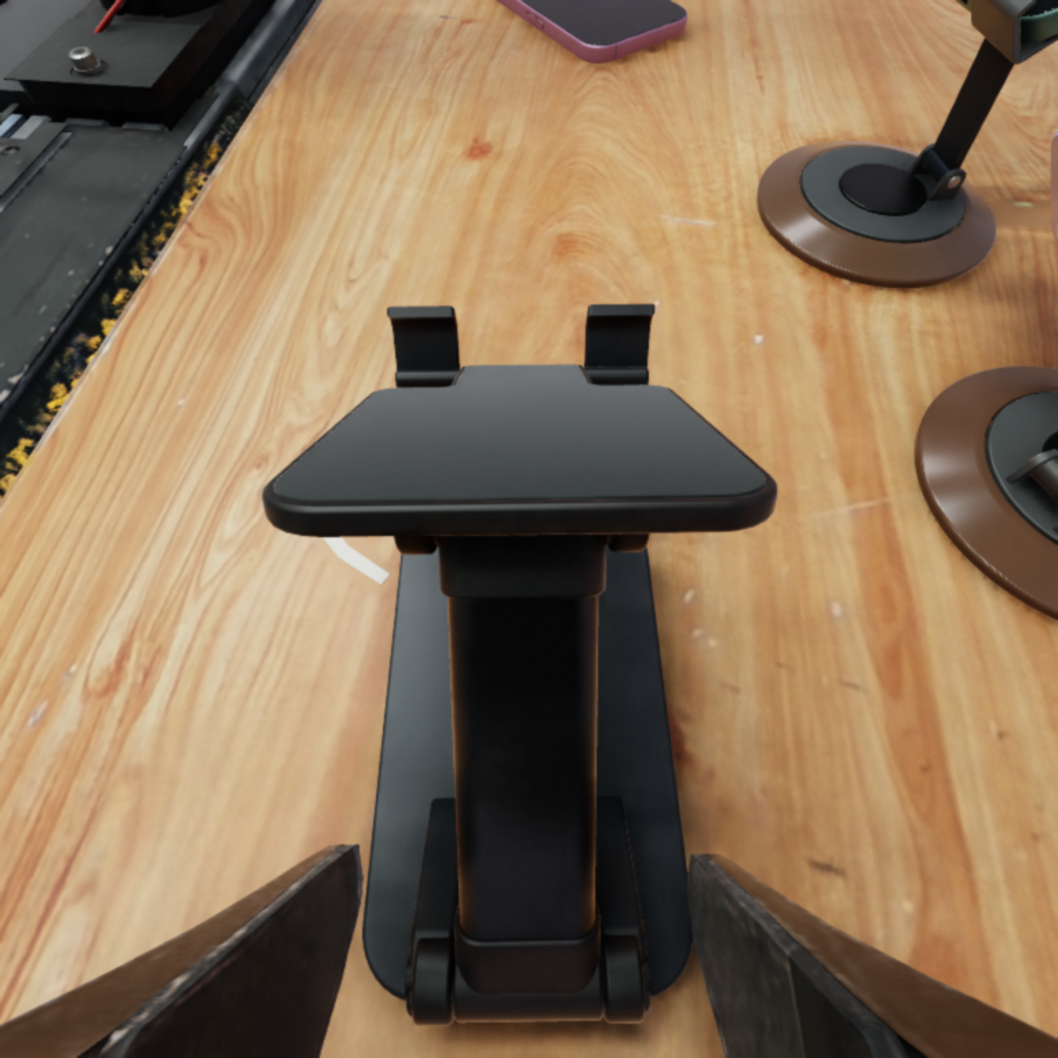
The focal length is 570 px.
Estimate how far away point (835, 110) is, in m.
0.281
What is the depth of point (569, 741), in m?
0.091
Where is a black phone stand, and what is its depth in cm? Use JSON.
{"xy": [521, 653], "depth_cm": 8.8}
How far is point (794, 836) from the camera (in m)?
0.132
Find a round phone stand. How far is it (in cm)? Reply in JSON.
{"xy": [807, 190], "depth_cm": 23.2}
